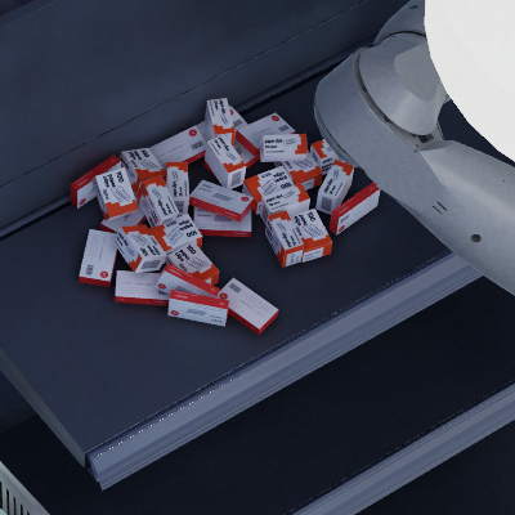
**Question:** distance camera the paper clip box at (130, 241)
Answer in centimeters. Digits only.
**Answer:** 386

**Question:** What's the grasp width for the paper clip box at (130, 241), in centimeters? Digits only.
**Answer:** 4

